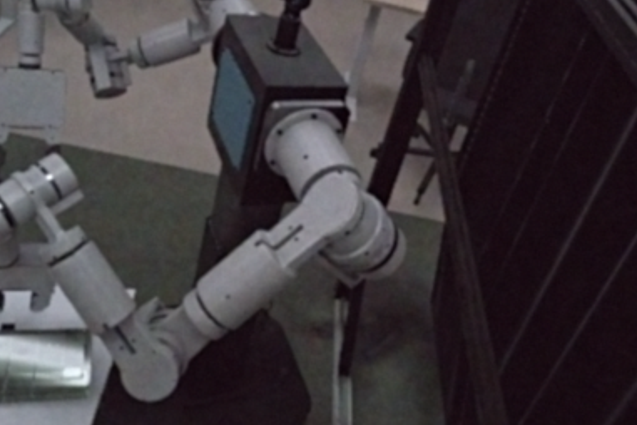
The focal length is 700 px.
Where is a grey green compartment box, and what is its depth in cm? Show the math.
Location: (50, 353)
Edges: (28, 329), (28, 402)
Size in the image = 402 - 329 = 73 px
True size ≈ 13.6 cm
Depth = focal length × true size / size in the image = 700 × 13.6 / 73 = 130.4 cm
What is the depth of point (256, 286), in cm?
104.9
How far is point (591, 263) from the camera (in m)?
1.327
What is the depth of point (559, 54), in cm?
171.7
